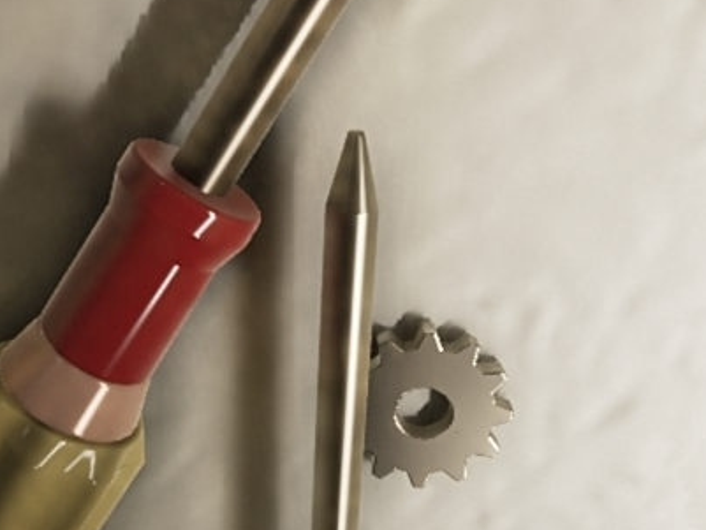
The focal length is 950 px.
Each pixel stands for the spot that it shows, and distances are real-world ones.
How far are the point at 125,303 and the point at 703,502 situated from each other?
5.0 cm

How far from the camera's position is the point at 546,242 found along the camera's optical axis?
0.070 meters

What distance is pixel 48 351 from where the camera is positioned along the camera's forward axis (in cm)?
6.1

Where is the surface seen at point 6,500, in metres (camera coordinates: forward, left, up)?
(0.060, 0.022, -0.015)

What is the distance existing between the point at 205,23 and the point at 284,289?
2.0cm

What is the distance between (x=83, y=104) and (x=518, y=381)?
0.126 ft

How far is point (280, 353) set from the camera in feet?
0.240

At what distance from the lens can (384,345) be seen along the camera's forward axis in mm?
71

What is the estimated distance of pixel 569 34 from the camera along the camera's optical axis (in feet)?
0.214

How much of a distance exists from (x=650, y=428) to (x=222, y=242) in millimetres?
38

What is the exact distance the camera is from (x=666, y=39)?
0.066m

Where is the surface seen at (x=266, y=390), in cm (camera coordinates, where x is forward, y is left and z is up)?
(7.4, 0.7, -1.0)

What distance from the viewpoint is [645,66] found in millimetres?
66

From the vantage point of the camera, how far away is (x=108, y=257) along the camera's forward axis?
59mm
